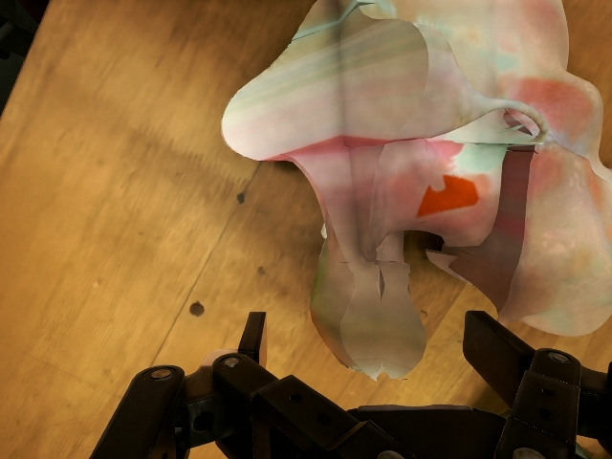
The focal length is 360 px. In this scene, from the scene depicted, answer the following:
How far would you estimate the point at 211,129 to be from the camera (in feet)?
0.700

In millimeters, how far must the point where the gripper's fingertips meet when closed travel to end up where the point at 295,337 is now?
82

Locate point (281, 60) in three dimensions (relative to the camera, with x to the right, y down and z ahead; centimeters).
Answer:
(-1.1, -7.9, 16.8)

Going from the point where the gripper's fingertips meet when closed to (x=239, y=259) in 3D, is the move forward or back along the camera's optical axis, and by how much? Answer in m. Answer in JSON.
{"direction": "forward", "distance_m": 0.060}

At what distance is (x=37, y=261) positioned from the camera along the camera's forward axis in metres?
0.224

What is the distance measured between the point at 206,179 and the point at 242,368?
14.1 cm

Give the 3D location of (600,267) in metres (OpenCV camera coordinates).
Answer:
(0.124, 0.016, 0.152)

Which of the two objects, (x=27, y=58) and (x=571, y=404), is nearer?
(x=571, y=404)

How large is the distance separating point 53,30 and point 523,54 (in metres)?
0.246

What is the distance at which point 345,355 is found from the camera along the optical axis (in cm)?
16.4

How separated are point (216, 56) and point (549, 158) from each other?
0.578 feet

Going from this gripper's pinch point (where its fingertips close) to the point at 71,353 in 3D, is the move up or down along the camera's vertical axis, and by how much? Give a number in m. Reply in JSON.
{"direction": "down", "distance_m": 0.039}

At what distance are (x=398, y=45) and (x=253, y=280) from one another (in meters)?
0.159

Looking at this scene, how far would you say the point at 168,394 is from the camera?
0.091 m

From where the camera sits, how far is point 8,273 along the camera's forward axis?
22.5 cm

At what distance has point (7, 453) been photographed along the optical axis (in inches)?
9.67

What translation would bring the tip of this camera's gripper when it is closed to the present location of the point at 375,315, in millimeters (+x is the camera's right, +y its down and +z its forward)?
(5, -5, -10)

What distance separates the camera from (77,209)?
0.219 meters

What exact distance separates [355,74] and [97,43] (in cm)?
15.5

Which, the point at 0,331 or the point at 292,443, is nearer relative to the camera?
the point at 292,443

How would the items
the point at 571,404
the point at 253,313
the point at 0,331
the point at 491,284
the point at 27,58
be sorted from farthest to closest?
the point at 0,331, the point at 27,58, the point at 491,284, the point at 253,313, the point at 571,404

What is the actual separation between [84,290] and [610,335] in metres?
0.347

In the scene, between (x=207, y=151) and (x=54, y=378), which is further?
(x=54, y=378)

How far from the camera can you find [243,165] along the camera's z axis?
0.218 metres

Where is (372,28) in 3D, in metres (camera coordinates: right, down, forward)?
(0.024, -0.073, 0.132)

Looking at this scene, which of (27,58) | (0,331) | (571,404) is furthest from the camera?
(0,331)

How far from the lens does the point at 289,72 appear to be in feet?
0.554
